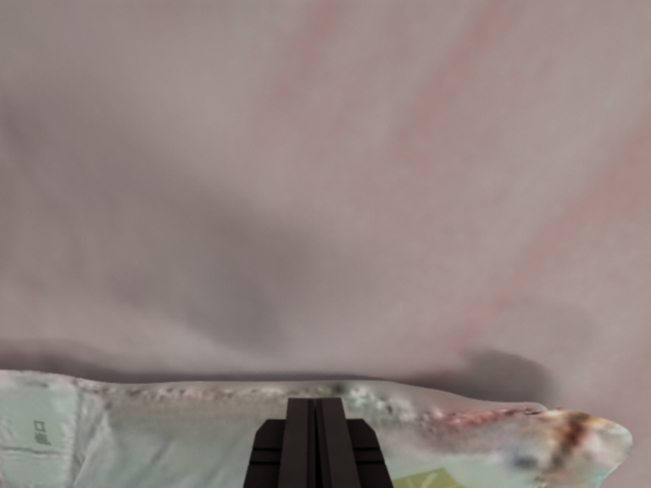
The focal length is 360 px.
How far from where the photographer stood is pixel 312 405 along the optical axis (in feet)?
0.288

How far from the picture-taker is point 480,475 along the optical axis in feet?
0.387

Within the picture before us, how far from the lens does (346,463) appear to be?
0.227 feet

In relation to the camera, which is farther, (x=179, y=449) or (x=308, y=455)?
(x=179, y=449)

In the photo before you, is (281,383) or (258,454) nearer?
(258,454)

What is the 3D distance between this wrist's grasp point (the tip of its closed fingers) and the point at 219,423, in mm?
49

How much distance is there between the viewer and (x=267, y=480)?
0.226 ft

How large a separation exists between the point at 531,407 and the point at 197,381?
0.374ft

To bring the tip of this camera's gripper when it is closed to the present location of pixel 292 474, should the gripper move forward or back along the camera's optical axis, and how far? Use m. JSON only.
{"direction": "back", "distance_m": 0.023}

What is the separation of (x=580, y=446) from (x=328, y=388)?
0.265ft

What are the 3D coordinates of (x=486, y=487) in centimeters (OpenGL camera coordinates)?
(5.1, -7.9, -12.0)

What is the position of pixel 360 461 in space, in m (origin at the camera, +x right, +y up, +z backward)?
(0.007, -0.045, -0.075)

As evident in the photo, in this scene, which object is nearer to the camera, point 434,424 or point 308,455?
point 308,455

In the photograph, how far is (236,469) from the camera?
4.58 inches

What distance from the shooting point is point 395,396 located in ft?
0.424

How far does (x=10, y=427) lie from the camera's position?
13.0 centimetres

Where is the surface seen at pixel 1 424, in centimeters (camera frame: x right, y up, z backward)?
(-12.2, -6.9, -13.0)

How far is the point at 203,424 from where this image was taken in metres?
0.121

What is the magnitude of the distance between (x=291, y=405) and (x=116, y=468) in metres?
0.079

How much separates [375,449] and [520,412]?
0.063 meters

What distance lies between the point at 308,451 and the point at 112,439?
0.090 metres

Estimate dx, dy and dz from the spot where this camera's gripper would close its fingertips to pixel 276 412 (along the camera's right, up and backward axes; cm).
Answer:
(-1.4, -0.7, -3.4)

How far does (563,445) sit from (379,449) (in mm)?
78

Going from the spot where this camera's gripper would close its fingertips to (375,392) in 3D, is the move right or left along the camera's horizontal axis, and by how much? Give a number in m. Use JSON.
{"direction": "right", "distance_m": 0.020}

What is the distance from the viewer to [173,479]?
0.382 ft
